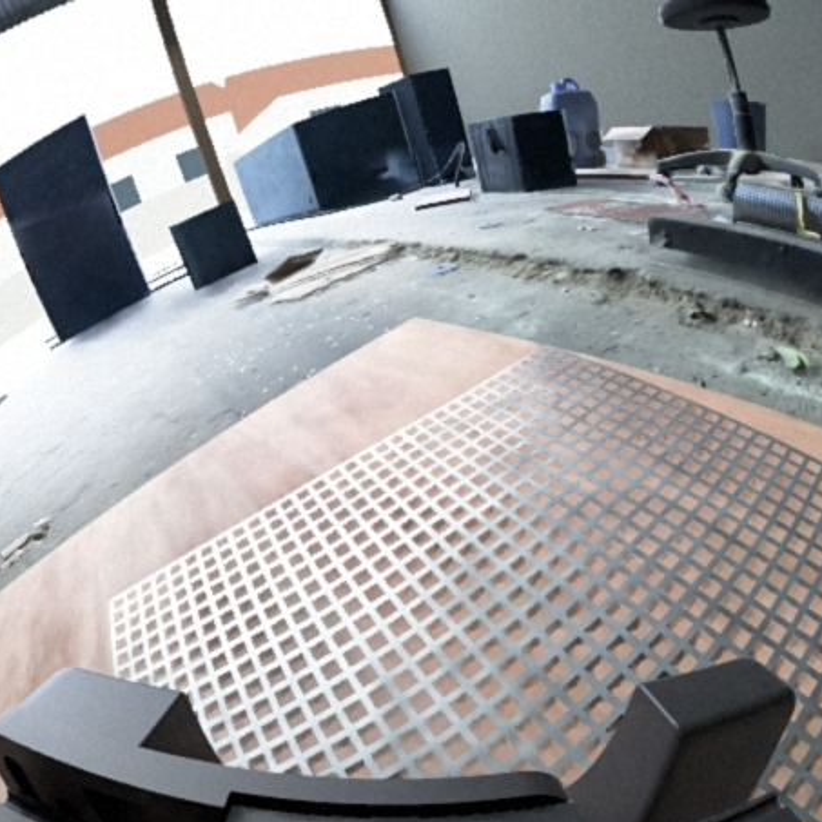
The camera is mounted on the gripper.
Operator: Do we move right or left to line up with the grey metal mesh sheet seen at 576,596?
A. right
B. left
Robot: A
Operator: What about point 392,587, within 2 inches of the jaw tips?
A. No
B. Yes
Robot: A
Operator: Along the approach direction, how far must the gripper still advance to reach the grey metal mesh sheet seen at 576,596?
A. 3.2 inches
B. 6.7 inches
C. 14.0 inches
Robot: A
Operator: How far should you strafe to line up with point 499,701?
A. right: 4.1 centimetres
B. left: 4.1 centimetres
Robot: A
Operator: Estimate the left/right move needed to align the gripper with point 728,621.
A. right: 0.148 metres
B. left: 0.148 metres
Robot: A
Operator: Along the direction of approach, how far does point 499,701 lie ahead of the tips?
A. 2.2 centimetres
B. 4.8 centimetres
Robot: B
